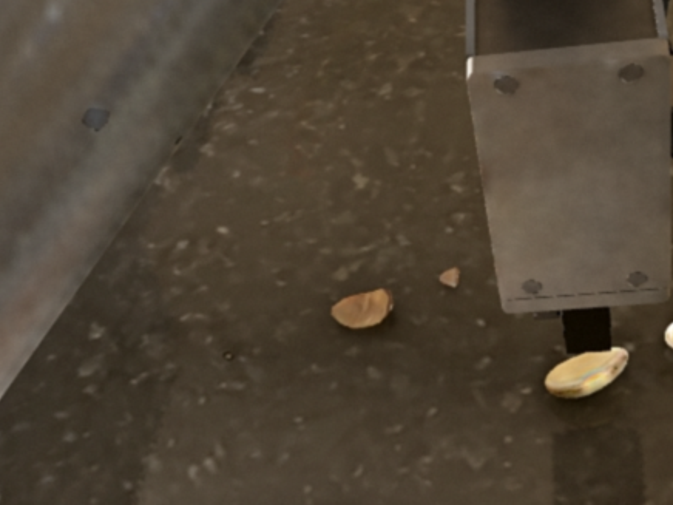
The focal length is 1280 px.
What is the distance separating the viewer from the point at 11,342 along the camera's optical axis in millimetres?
237

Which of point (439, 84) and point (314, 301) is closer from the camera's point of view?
point (314, 301)

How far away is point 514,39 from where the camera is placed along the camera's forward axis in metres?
0.282

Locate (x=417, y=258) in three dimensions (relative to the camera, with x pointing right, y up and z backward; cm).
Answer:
(3.4, -0.3, -54.4)

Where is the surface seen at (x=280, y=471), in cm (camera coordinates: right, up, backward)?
(-2.1, -8.3, -48.4)

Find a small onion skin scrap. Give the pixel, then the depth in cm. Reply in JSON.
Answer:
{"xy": [382, 300], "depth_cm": 52.6}

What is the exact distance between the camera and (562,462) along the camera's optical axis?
463mm

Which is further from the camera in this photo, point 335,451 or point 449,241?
point 449,241

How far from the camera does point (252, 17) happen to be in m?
0.222

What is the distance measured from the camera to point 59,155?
216mm

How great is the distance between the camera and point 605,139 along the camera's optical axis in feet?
0.945

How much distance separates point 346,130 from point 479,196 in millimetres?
81

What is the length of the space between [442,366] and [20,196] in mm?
306

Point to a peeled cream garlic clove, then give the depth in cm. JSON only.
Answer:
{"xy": [564, 376], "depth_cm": 47.2}

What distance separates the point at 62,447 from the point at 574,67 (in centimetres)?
31.1

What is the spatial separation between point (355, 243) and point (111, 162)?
0.339 meters

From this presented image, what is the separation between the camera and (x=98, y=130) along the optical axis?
0.216 m

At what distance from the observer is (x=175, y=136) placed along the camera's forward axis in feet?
0.757
